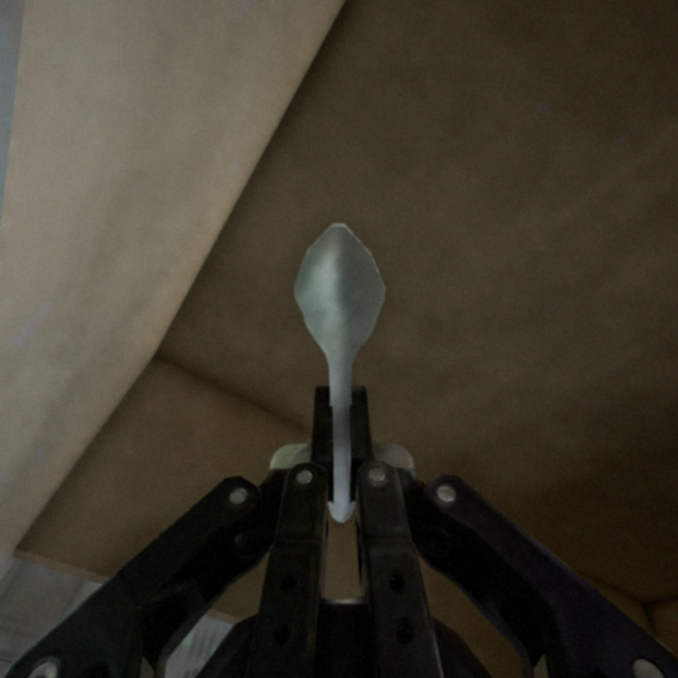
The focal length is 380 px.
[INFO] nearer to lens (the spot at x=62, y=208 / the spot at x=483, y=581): The spot at x=62, y=208.
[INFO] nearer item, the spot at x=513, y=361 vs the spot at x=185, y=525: The spot at x=185, y=525.
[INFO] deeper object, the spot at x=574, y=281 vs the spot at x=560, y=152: The spot at x=574, y=281.
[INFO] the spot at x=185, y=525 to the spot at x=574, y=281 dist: 15.8cm.
